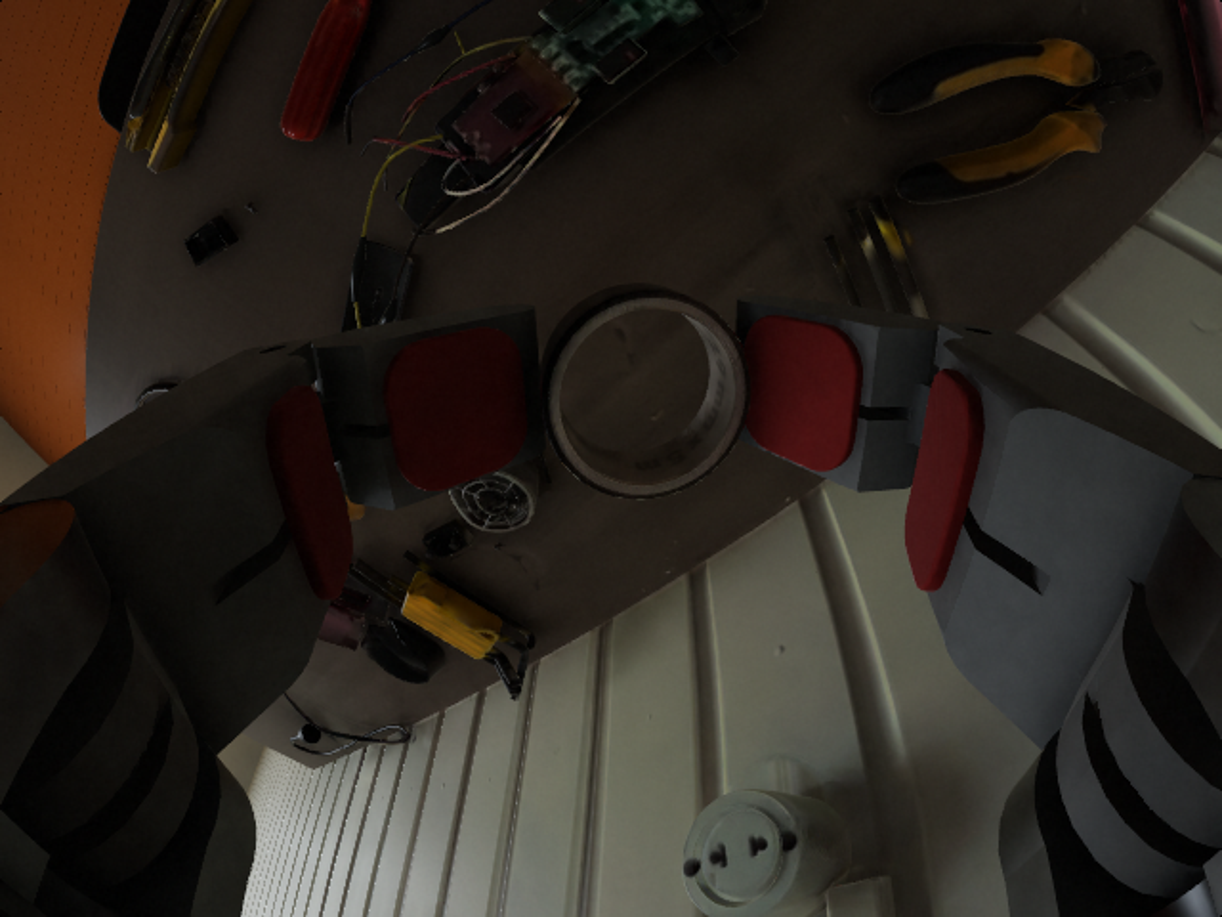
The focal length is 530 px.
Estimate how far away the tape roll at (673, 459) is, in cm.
11.8
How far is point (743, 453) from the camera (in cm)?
25.0
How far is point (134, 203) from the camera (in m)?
0.170
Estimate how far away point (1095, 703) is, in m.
0.028
